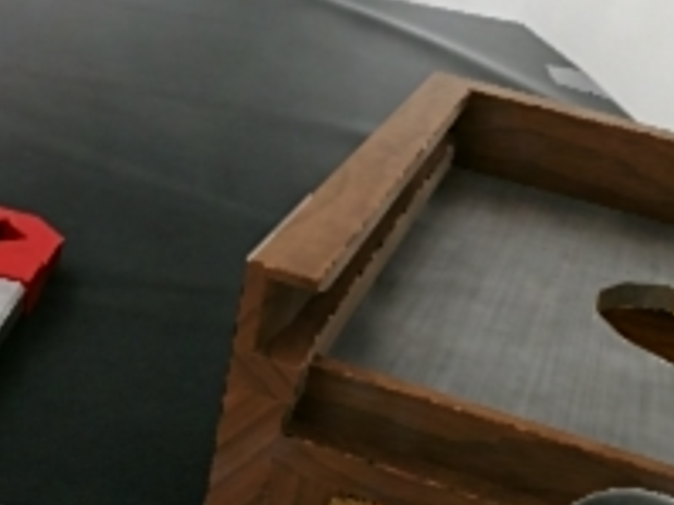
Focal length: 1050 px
I'm trying to tell which is farther from the camera, the spot at x=553, y=35 or the spot at x=662, y=262.
A. the spot at x=662, y=262
B. the spot at x=553, y=35
Answer: B
What's the camera's distance to the spot at x=330, y=428?
A. 160 millimetres
B. 81 millimetres
C. 113 millimetres
D. 225 millimetres
Answer: A
Please compare the spot at x=377, y=249 and the spot at x=418, y=428 and say which is nearer to the camera.
A. the spot at x=418, y=428
B. the spot at x=377, y=249
Answer: A
How far off is the spot at x=252, y=479 from whoever took this picture?
A. 39 millimetres
B. 79 millimetres
C. 161 millimetres
D. 327 millimetres
Answer: C
What's the distance from my viewpoint to the spot at x=340, y=327?
A. 176 millimetres
B. 272 millimetres
Answer: A
